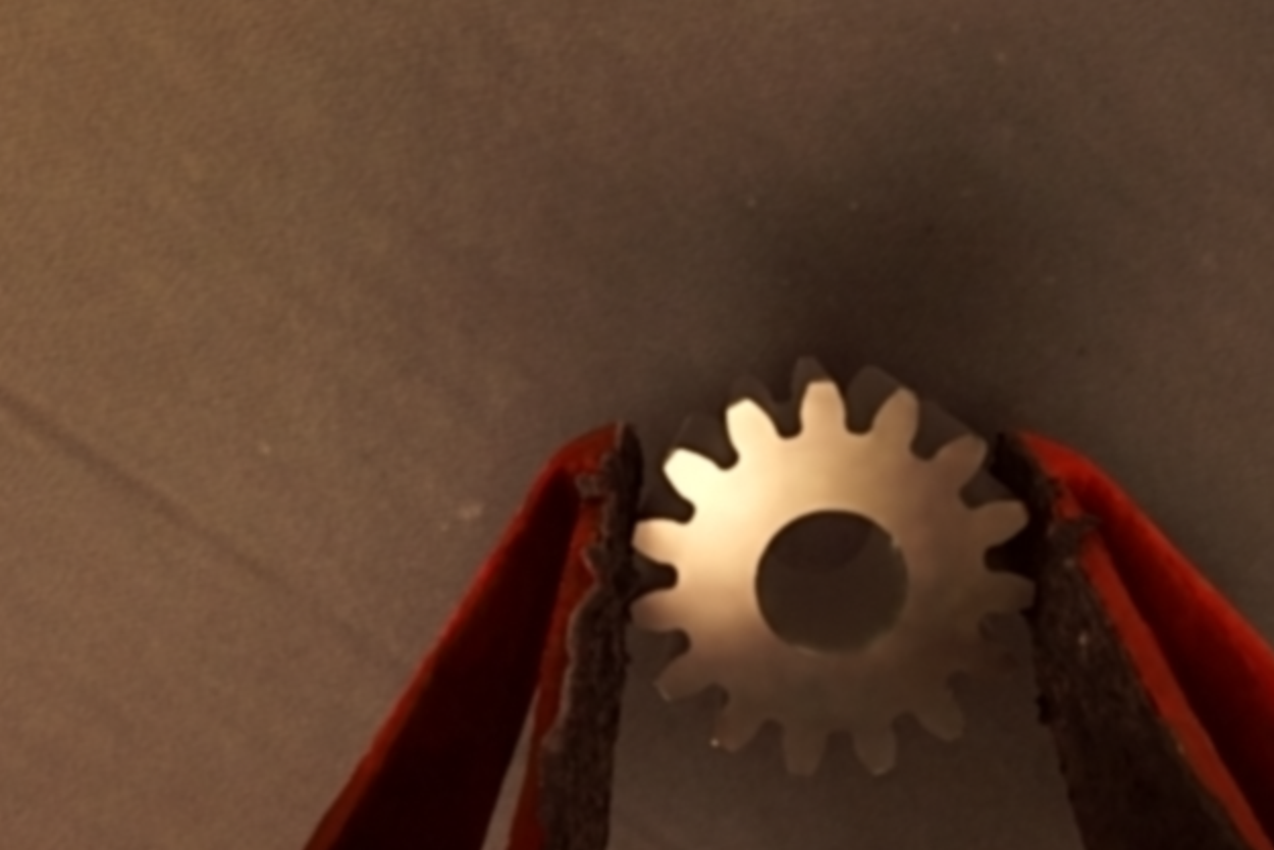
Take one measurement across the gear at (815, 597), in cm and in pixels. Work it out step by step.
Real size ~ 4.4 cm
Edges: (719, 745), (939, 408)
Size in pixels = sqrt((939 - 719)**2 + (745 - 408)**2) = 402 px
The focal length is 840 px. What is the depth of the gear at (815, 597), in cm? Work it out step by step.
Depth = focal length * real size / size in pixels = 840 * 4.4 / 402 = 9.2 cm
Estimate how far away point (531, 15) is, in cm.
12.7
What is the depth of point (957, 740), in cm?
14.2
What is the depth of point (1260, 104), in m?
0.131
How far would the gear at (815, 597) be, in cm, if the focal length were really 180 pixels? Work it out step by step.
Depth = focal length * real size / size in pixels = 180 * 4.4 / 402 = 2.0 cm
